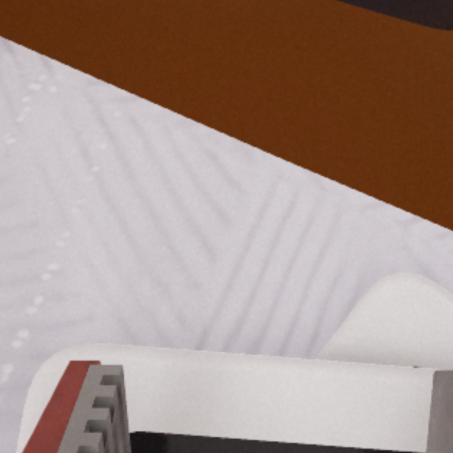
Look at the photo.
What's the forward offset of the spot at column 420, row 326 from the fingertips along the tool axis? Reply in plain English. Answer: The approach depth from the fingertips to the spot at column 420, row 326 is about 40 mm.
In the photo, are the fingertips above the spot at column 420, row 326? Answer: No.
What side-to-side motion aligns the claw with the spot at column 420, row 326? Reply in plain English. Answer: Lining my fingers up with the spot at column 420, row 326 takes a sideways move of 26 mm to the right.
